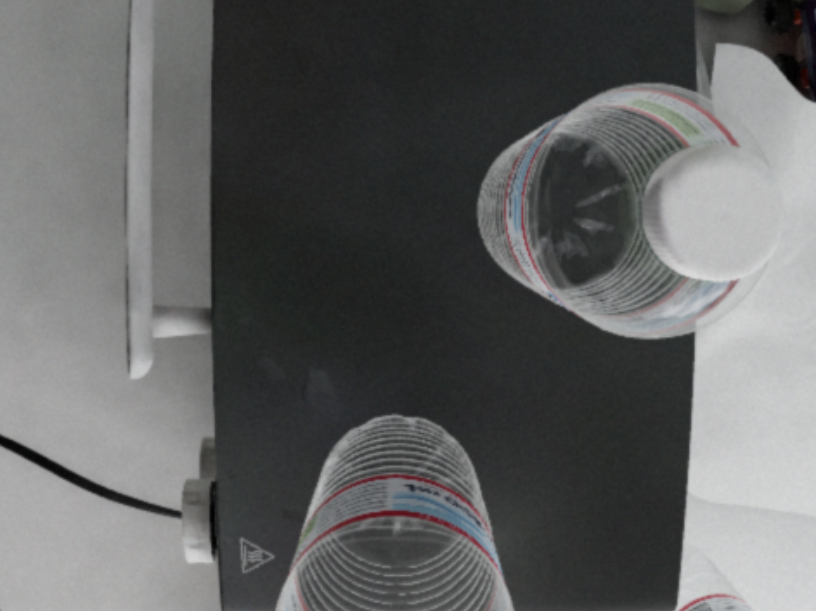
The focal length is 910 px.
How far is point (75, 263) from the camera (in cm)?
57.0
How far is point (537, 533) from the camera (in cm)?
37.0
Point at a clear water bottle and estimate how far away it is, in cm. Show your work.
Location: (428, 542)
Endpoints: (289, 573), (503, 576)
Apparent span = √((503 − 289)² + (576 − 573)²) = 214 px
Actual span ≈ 5.4 cm
Depth = focal length × actual span / apparent span = 910 × 5.4 / 214 = 23.0 cm
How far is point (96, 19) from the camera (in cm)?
56.0
